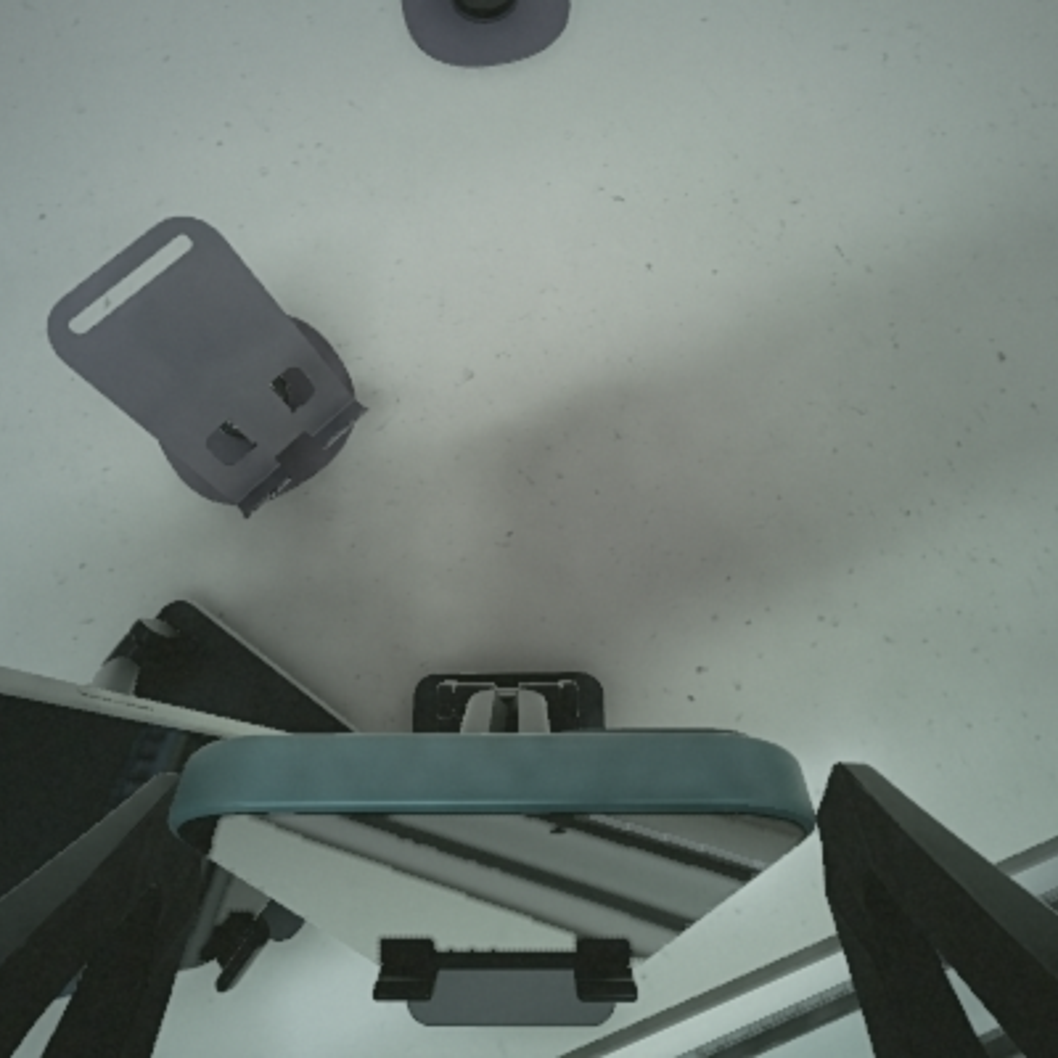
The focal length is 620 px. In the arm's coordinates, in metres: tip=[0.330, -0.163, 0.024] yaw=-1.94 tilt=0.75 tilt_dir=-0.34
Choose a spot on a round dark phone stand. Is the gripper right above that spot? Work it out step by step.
Round dark phone stand: at (244, 400)
Spot straight below the gripper: (515, 753)
Offset right in the image ≈ -0.092 m
Offset up in the image ≈ 0.109 m
Image right, in the arm's axes = (cos(yaw), sin(yaw)) = (cos(-1.94), sin(-1.94)) = (-0.361, -0.933)
Image up, in the arm's axes = (-sin(yaw), cos(yaw)) = (0.933, -0.361)
Move = offset right × image right + offset up × image up = -0.092 × (-0.361, -0.933) + 0.109 × (0.933, -0.361) = (0.135, 0.046) m
New position = tip + move = (0.330, -0.163) + (0.135, 0.046) = (0.465, -0.117) m
Length of the move = √(0.135² + 0.046²) = 0.143 m
Lined up (within 0.02 m)? 0.143 ≥ 0.02, so no
